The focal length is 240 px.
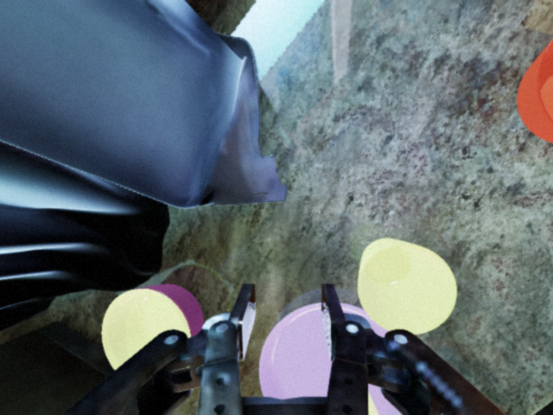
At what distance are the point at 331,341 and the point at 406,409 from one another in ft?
0.118

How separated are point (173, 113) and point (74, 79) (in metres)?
0.070

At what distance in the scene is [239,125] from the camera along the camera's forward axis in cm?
30.3

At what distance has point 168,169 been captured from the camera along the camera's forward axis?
0.815ft

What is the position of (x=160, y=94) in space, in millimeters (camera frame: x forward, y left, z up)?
(197, 91, 89)

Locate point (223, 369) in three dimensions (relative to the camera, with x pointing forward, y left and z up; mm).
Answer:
(80, 17, -53)

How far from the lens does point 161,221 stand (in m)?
0.333

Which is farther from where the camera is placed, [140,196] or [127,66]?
[140,196]

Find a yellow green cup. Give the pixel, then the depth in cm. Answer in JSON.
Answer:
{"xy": [403, 287], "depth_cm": 25.6}

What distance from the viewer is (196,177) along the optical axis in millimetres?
282

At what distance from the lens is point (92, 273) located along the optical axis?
1.184 feet

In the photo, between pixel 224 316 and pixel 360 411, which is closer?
pixel 360 411

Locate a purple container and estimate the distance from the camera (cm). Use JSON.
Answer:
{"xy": [178, 292], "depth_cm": 31.7}

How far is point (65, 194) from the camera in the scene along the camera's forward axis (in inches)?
10.30

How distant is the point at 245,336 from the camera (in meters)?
0.122

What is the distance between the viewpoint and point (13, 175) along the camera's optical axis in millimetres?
213

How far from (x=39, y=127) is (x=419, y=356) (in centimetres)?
24.4

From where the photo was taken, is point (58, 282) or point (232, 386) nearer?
point (232, 386)

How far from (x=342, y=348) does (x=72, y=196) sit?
1.003ft
